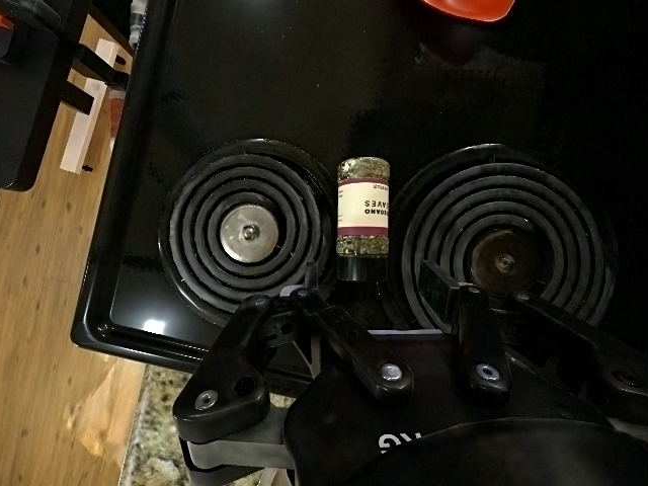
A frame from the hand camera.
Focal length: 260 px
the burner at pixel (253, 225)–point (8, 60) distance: 0.360 meters
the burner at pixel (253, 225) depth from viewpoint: 0.234 meters
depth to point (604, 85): 0.254 meters
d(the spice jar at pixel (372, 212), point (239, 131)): 0.155 meters
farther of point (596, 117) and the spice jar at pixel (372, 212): Point (596, 117)
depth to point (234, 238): 0.234 meters
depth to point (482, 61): 0.253 meters
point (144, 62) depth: 0.239 meters
